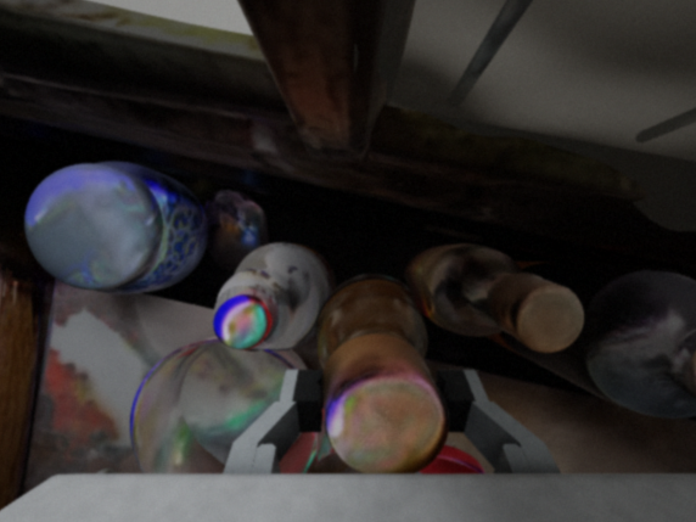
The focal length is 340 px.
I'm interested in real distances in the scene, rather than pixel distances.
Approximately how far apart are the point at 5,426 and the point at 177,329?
207mm

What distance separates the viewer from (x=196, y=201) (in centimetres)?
35.4

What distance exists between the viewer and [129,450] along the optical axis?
38.6 centimetres

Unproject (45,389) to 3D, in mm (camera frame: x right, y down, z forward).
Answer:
(-348, 149, 386)

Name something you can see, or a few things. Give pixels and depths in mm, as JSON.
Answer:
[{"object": "rounded lid", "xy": [67, 233], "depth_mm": 276}, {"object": "bottle", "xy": [444, 285], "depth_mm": 237}]

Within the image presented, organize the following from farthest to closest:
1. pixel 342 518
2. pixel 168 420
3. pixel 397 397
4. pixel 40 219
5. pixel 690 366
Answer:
1. pixel 168 420
2. pixel 40 219
3. pixel 690 366
4. pixel 397 397
5. pixel 342 518

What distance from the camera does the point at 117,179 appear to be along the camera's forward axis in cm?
27.4

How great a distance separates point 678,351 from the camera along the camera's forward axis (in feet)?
0.532

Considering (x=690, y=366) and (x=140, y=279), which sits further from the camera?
(x=140, y=279)

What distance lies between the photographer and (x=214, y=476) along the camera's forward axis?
88 mm

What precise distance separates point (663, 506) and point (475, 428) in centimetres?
5.1

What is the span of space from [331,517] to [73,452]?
470 mm

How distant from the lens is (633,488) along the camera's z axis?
0.083 meters

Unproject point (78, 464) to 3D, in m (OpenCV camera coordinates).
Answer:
(-0.314, 0.237, 0.388)

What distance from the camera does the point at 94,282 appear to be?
0.280 metres

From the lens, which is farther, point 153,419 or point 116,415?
point 116,415

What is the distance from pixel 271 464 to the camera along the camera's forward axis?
0.319 feet

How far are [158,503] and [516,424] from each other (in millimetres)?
106
